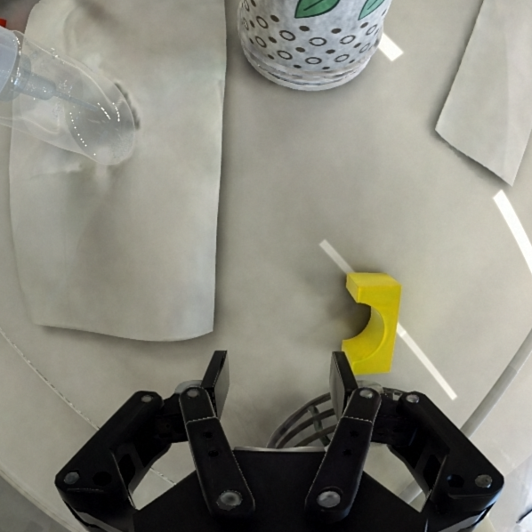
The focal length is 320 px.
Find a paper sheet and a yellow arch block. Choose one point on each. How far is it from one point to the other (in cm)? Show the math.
Paper sheet: pixel (494, 117), depth ≈ 16.8 cm
Yellow arch block: pixel (377, 292), depth ≈ 18.1 cm
Offset across the image ≈ 16.1 cm
Depth offset = 18.1 - 16.8 = 1.3 cm
Straight-line distance = sqrt(offset across the image^2 + depth offset^2) = sqrt(16.1^2 + 1.3^2) = 16.2 cm
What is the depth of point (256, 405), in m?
0.24
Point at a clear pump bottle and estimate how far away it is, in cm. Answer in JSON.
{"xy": [72, 116], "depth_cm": 11.8}
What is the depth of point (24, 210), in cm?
18.3
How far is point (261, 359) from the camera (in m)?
0.23
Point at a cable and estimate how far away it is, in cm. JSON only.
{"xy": [489, 400], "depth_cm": 12.4}
